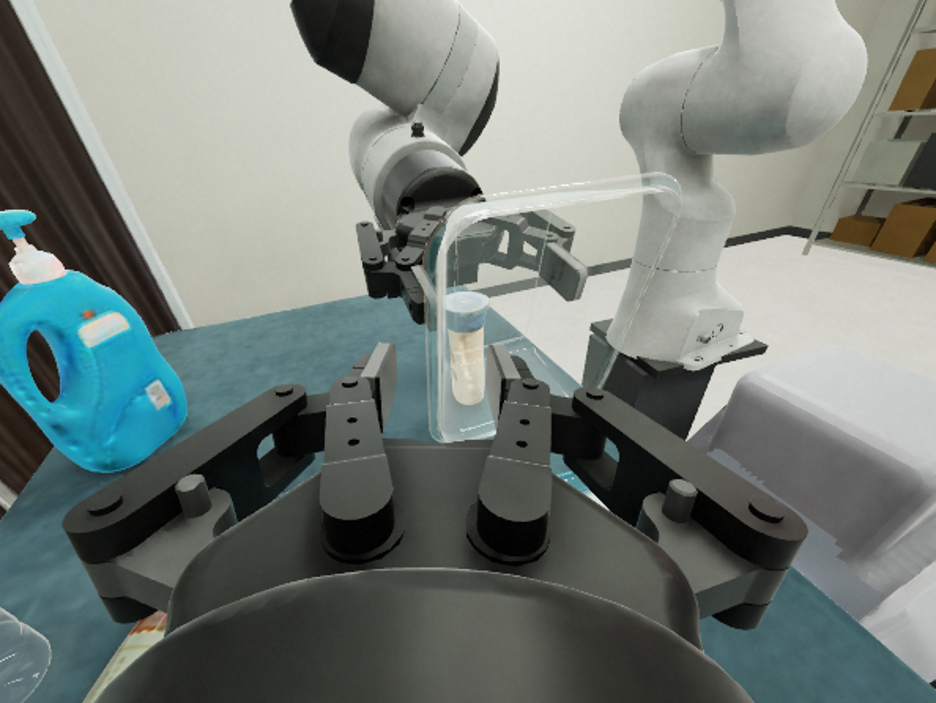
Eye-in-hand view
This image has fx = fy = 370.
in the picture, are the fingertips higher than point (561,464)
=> Yes.
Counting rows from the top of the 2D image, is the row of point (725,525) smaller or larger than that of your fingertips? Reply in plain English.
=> The row number is larger for point (725,525).
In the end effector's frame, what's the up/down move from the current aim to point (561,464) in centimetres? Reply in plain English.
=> Seen from the wrist camera, point (561,464) sits off the gripper axis vertically, at 21.1 cm down.
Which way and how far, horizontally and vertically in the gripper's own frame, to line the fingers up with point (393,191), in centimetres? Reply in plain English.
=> The alignment correction needed for point (393,191) in the gripper's own frame is 3.8 cm to the left and 7.4 cm up.
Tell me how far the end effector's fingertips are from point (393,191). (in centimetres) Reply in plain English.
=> Distance from the claw tips to point (393,191) is estimated at 18.2 cm.
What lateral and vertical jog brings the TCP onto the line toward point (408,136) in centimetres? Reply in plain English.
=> The gripper is lined up with point (408,136) once it moves 2.8 cm to the left and 11.6 cm up.
